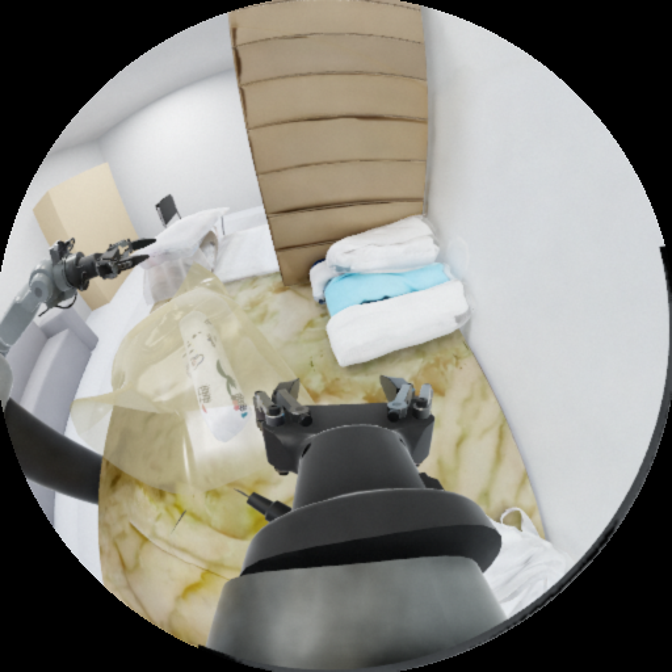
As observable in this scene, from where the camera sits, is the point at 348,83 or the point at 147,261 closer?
the point at 348,83

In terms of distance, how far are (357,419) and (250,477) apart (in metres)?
0.240

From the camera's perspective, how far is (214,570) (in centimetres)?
16.7

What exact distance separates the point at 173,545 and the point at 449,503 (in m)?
0.396

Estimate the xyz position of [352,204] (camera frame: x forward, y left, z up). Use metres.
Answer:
(0.395, -0.031, 0.248)

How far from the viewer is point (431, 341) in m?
0.385

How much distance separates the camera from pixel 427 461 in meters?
0.261

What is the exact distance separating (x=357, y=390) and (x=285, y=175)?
14.71 inches

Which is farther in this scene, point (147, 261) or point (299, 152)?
point (147, 261)

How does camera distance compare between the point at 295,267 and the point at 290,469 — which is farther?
the point at 295,267

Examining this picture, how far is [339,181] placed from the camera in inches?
14.01

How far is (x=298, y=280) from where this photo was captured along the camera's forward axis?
0.506m

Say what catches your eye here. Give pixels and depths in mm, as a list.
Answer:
- rolled blue shirt (394, 284): 397 mm
- brown cardboard box (299, 227): 414 mm
- rolled white shirt (376, 328): 332 mm

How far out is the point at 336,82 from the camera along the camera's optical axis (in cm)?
21.2

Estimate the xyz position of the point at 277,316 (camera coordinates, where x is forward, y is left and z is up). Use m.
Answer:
(0.453, 0.115, 0.037)

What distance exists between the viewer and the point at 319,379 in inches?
14.01

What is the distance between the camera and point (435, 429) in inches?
11.32

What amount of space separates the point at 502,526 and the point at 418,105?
2.099ft
